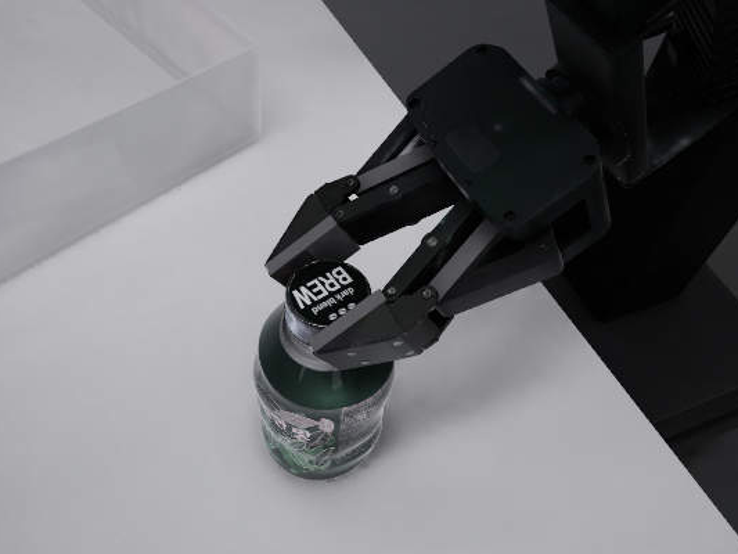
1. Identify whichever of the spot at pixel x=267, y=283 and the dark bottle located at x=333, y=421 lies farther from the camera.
The spot at pixel x=267, y=283
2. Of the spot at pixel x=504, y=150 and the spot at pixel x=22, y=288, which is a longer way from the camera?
The spot at pixel x=22, y=288
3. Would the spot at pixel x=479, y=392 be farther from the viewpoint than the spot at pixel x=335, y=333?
Yes
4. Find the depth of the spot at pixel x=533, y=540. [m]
Around 0.373m
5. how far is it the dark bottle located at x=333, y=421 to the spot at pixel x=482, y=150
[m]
Around 0.143m
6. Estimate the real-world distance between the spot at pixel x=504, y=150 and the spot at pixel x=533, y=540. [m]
Around 0.223m
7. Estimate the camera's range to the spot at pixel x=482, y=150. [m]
Around 0.264m
